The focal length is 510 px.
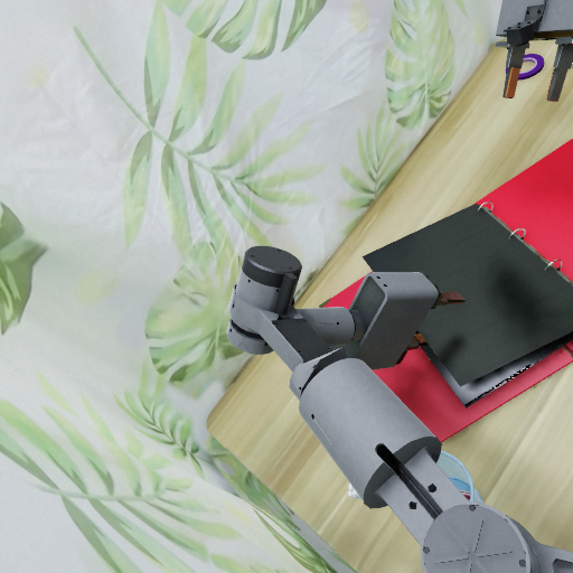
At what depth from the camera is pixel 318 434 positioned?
40.7 cm

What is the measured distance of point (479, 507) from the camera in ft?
1.09

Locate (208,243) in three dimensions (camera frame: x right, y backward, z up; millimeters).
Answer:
(-112, -743, 62)

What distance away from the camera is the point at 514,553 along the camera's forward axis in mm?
309

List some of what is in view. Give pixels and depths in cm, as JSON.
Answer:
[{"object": "purple ribbon roll", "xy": [529, 74], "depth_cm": 100.6}]

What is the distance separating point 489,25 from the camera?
108.2cm

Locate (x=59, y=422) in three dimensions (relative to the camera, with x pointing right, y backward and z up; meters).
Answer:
(-0.206, -0.468, -0.124)

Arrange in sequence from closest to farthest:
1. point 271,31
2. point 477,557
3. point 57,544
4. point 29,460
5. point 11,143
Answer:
point 57,544, point 477,557, point 29,460, point 11,143, point 271,31

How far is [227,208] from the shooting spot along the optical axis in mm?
765

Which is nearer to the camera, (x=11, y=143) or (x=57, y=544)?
(x=57, y=544)

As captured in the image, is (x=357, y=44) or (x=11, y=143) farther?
(x=357, y=44)

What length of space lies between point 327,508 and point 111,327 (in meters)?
0.40

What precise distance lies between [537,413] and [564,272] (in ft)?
0.72

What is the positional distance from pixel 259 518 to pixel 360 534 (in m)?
0.14

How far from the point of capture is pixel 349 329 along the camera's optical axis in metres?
0.60

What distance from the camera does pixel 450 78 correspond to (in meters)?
1.05

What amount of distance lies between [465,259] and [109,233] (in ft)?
1.71

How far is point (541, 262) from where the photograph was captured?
75.7 cm
